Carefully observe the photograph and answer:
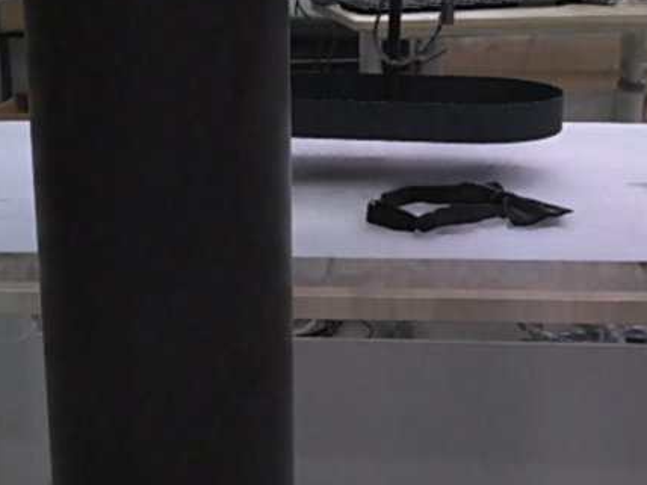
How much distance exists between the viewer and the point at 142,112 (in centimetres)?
58.2

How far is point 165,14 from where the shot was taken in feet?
1.876

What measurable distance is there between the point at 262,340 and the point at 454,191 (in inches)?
14.43

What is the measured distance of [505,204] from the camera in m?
0.937

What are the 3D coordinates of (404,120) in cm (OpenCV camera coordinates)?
(6.3, -9.6, 101.0)

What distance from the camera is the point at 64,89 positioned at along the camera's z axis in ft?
1.941

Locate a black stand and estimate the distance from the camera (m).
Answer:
(342, 117), 1.016 m

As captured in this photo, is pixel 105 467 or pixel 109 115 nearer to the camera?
pixel 109 115

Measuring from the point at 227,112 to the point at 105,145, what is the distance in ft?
0.190

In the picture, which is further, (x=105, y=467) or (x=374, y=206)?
(x=374, y=206)

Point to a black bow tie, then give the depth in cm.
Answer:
(514,206), 94.3 cm

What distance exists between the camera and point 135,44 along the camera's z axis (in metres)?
0.574

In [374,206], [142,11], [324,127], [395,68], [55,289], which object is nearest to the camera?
[142,11]

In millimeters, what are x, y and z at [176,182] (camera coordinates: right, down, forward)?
(-68, -28, 593)

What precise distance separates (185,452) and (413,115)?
45.1 cm

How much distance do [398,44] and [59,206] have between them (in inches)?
22.70

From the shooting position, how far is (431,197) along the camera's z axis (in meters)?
0.970

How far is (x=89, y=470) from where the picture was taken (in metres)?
0.640

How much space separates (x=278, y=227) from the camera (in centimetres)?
63.6
